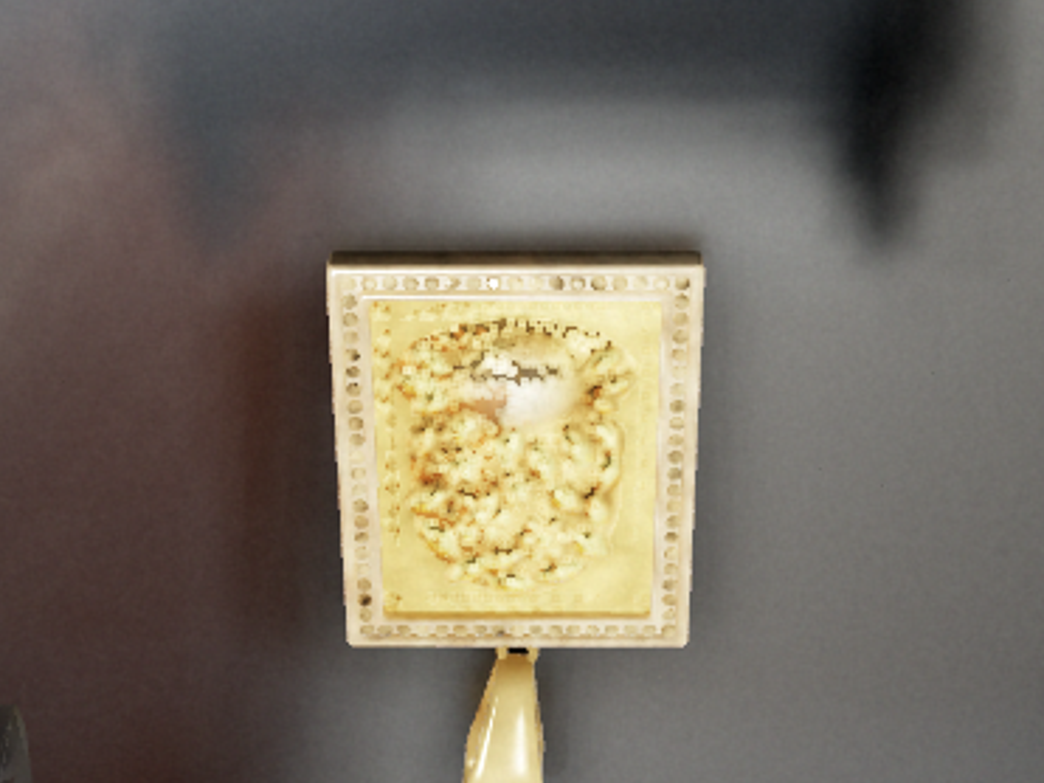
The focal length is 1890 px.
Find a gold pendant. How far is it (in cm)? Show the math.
Pixel: (471, 522)
Edges: (341, 535), (691, 535)
Apparent size = 691 − 341 = 350 px
Actual size ≈ 3.8 cm
Distance = focal length × actual size / apparent size = 1890 × 3.8 / 350 = 20.5 cm
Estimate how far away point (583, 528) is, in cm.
20.5
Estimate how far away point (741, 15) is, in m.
0.182
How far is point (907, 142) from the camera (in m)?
0.188
